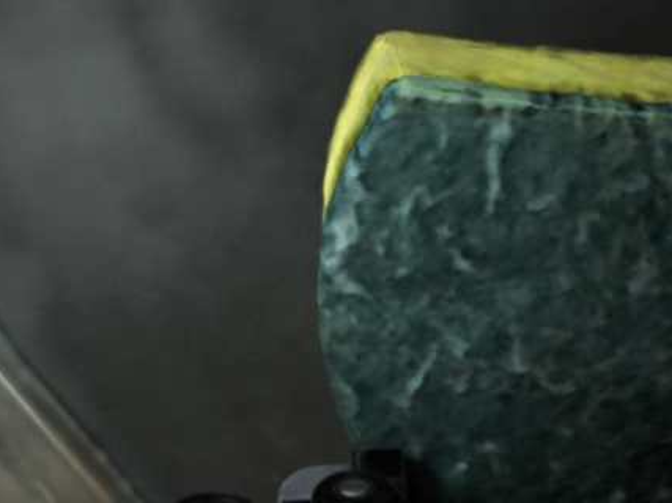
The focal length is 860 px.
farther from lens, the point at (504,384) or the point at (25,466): The point at (25,466)
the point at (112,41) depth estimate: 20.1cm
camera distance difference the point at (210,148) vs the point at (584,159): 9.7cm
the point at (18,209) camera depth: 21.8cm
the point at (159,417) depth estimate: 24.1cm
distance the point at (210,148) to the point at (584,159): 11.7cm
